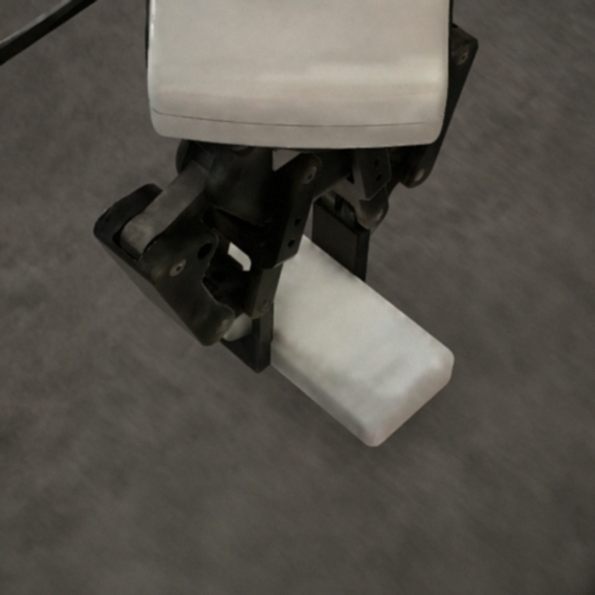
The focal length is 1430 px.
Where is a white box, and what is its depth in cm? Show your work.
Position in the image: (347, 364)
Opposite edges: (307, 394), (383, 298)
Apparent span = sqrt((383 - 307)^2 + (394 - 298)^2) = 122 px
Actual span: about 4.3 cm
Distance = focal length * actual span / apparent span = 1430 * 4.3 / 122 = 50.4 cm
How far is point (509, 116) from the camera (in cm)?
62.0
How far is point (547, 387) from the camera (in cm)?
54.4
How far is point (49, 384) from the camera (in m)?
0.55
